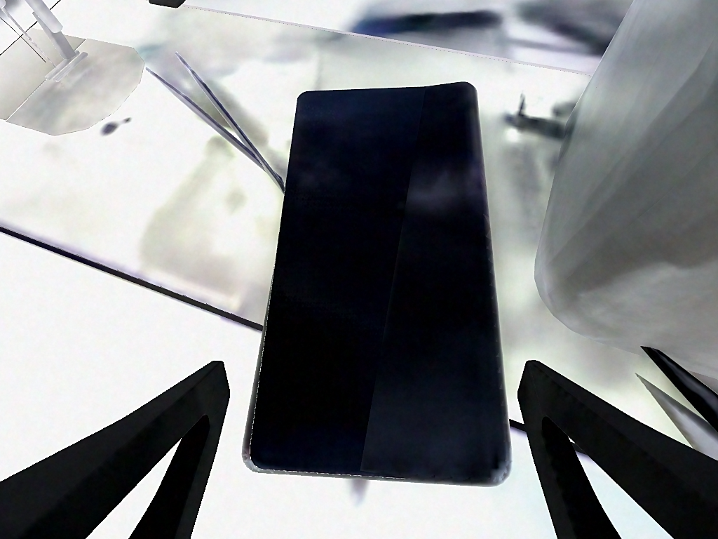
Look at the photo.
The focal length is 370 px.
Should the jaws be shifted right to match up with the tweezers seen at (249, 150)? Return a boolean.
False
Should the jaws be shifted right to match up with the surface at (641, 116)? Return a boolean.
True
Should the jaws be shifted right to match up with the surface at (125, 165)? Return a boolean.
False
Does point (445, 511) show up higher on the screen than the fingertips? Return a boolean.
False.
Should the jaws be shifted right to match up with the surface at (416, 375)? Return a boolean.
True
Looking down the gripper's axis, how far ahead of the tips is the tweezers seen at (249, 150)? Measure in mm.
103mm.
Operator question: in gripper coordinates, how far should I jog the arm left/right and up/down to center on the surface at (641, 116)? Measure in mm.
Right: 63mm, up: 69mm.
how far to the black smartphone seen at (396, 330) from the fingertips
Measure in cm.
2.8cm.
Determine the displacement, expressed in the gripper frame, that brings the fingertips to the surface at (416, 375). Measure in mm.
Right: 15mm, down: 12mm, forward: 13mm.
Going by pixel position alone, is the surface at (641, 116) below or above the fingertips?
Above.
